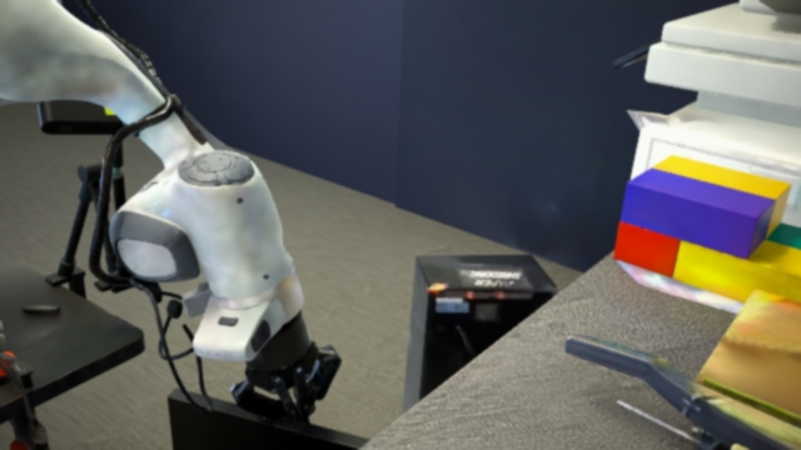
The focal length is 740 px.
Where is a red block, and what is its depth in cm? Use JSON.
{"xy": [630, 244], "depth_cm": 115.8}
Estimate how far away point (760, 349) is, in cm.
86.8
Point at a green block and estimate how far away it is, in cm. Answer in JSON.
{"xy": [786, 238], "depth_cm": 112.6}
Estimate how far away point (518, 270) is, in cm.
188.7
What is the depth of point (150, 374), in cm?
228.1
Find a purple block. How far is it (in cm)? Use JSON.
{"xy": [724, 223], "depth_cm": 105.5}
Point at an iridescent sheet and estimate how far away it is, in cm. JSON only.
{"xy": [641, 275], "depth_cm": 113.6}
